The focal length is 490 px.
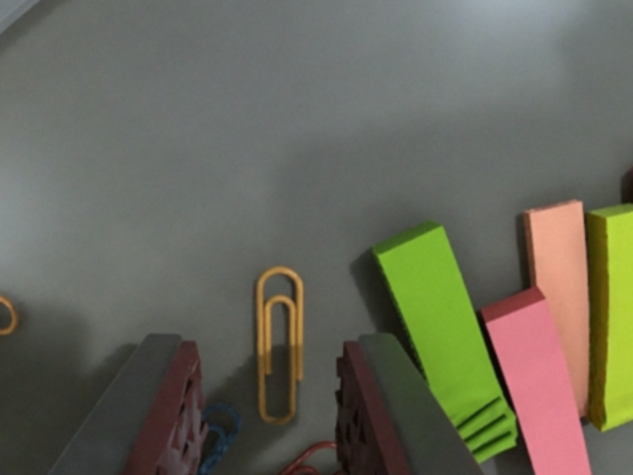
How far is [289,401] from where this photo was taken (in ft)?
0.307

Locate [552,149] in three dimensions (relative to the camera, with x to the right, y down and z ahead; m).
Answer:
(0.047, -0.018, 0.091)

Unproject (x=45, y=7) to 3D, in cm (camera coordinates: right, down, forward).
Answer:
(-5.1, -4.5, 7.8)

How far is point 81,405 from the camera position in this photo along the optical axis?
93mm

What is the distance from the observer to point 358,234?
0.091 metres

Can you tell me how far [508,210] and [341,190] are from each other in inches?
1.32

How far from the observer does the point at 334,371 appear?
0.095 m

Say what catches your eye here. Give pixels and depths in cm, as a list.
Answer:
- blue paper clip [214,450]: 9.4 cm

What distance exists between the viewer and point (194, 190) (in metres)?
0.087

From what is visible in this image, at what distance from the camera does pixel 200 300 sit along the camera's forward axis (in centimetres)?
9.1

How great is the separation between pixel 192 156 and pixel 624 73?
91 mm

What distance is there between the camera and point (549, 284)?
0.092 m

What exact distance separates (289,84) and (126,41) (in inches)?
1.22

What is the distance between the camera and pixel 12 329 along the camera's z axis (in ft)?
0.284

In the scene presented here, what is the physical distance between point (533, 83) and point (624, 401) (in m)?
0.072
